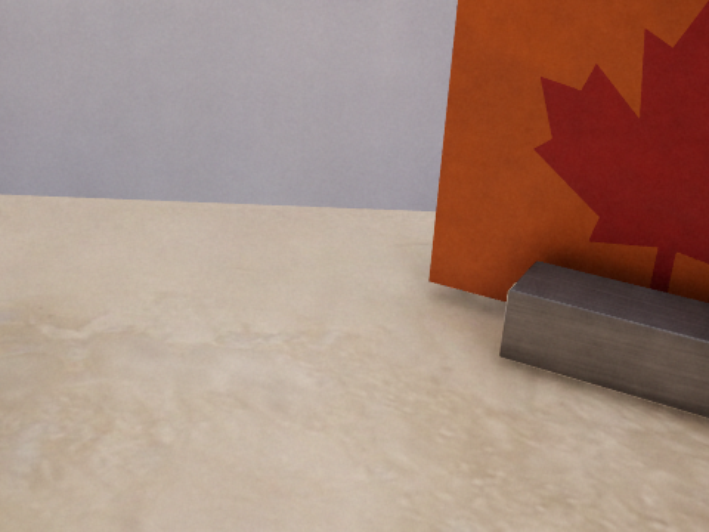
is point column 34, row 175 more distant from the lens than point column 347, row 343 yep
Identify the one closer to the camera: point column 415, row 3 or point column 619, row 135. I'd say point column 619, row 135.
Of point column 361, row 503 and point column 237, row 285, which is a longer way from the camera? Point column 237, row 285 is further.
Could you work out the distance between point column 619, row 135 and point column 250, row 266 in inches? roughly 5.0 in
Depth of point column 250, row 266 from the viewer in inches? It's about 12.8 in away.
